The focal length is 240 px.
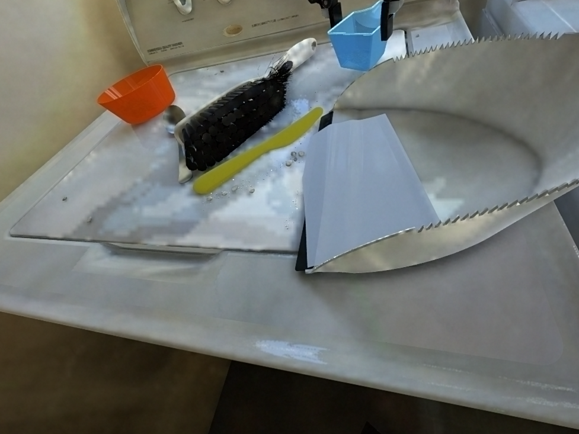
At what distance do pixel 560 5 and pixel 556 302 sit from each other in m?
0.454

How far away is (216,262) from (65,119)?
0.557m

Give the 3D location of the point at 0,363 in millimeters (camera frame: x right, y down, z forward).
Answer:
(-481, 250, 475)

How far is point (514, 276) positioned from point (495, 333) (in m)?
0.040

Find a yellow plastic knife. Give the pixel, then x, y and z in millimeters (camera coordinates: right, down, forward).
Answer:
[202, 183], at (-89, -37, 273)

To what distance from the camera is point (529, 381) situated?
0.108 metres

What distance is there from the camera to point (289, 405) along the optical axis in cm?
89.7

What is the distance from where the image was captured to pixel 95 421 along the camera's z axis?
605 mm

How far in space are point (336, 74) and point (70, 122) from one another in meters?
0.558

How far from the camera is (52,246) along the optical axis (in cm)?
31.2

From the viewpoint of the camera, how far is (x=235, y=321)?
0.182 metres

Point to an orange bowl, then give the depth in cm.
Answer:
(137,89), 39.4 cm

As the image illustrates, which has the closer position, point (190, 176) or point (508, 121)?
point (508, 121)

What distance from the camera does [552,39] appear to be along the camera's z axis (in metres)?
0.143

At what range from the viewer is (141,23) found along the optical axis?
567mm

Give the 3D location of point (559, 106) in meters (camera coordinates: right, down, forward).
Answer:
(0.197, -0.080, 0.148)

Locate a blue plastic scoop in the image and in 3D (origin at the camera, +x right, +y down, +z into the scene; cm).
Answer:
(351, 49), at (8.4, -21.3, 29.3)

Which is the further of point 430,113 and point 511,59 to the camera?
point 430,113

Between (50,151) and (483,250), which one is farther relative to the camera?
(50,151)

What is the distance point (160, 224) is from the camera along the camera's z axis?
0.271m
